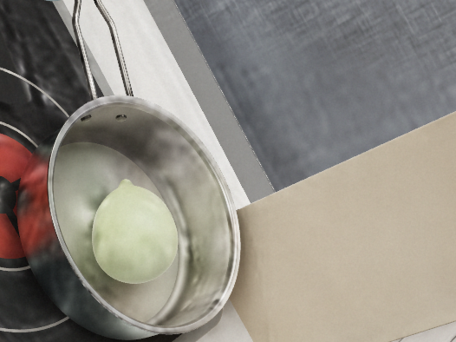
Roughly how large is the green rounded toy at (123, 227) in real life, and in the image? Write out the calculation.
True size ≈ 3.6 cm
Edges: (100, 205), (167, 268)
Size in the image = √((167 − 100)² + (268 − 205)²) = 92 px
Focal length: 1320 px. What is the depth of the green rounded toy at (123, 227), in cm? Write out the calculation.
Distance from the camera = focal length × true size / size in the image = 1320 × 3.6 / 92 = 51.7 cm
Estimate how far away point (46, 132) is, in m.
0.530
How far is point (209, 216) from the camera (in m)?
0.556
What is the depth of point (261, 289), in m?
0.567
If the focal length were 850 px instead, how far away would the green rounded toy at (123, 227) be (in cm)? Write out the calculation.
Distance from the camera = focal length × true size / size in the image = 850 × 3.6 / 92 = 33.3 cm
